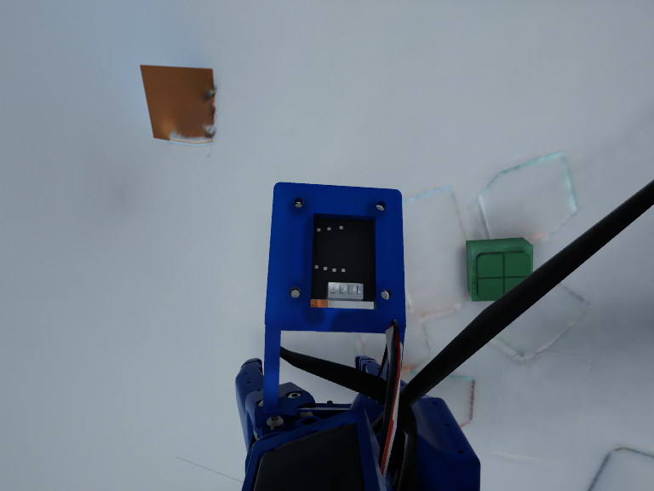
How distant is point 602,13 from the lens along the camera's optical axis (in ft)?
0.600

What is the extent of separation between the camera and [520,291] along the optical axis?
0.346 ft

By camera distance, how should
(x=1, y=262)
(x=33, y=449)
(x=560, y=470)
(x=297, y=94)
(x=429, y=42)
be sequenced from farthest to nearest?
(x=33, y=449), (x=1, y=262), (x=560, y=470), (x=297, y=94), (x=429, y=42)

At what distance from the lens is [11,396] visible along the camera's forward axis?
348 millimetres

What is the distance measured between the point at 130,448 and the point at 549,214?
0.383 m

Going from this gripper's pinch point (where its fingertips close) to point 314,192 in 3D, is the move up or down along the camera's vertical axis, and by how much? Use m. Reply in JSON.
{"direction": "up", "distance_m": 0.080}

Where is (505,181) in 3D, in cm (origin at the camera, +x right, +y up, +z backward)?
(10.2, 3.6, -21.1)

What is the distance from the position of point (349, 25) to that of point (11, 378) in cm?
41.5

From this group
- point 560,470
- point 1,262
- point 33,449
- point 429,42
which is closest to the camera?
point 429,42

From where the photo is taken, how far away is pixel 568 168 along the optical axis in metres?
0.203

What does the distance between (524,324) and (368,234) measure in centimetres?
15.8

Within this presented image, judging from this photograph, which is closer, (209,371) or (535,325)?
(535,325)

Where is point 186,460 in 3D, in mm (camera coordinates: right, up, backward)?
(-122, -187, -320)

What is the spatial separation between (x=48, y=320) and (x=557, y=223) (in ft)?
1.278

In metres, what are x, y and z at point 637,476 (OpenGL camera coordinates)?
(0.200, -0.148, -0.238)

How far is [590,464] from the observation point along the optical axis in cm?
24.3

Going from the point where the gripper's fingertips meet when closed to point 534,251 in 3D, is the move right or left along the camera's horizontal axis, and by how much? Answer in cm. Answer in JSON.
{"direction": "right", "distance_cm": 12.0}

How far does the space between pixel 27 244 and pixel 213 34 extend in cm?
22.6

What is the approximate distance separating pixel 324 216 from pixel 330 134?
11.7cm

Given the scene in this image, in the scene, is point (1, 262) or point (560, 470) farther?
point (1, 262)

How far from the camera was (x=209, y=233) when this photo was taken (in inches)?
10.24

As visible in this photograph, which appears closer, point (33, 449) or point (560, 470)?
point (560, 470)

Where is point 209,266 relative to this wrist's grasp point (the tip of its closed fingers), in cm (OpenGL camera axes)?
(-8.8, 4.7, -6.7)

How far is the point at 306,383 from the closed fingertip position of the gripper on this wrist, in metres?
0.086

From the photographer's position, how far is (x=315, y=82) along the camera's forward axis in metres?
0.220

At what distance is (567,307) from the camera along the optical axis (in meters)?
0.221

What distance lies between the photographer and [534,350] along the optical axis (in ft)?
0.761
